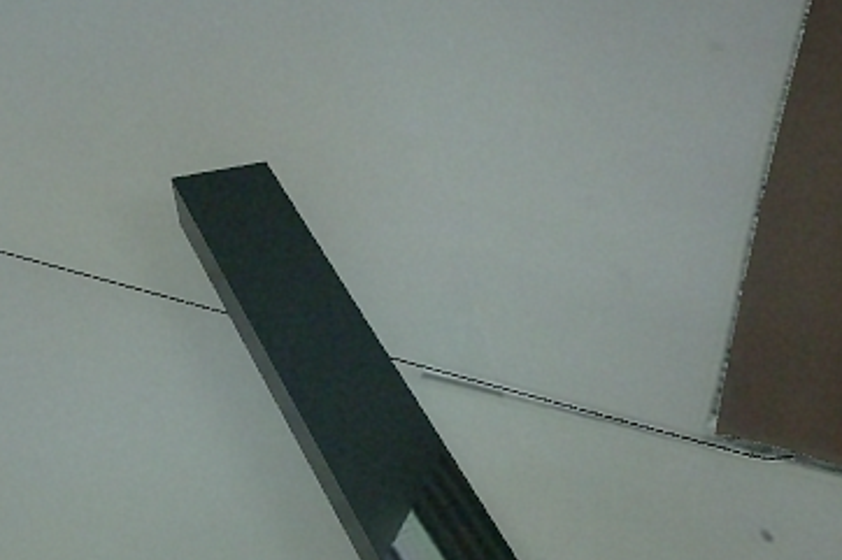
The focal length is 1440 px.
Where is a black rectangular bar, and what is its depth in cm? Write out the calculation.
Position in the image: (270, 249)
Opposite edges: (307, 458), (416, 399)
Span in pixels = sqrt((416 - 307)^2 + (458 - 399)^2) = 124 px
Physical span: about 5.7 cm
Distance = focal length * physical span / span in pixels = 1440 * 5.7 / 124 = 66.2 cm
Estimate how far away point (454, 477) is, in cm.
60.9
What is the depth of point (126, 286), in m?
0.732
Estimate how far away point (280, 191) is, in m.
0.711
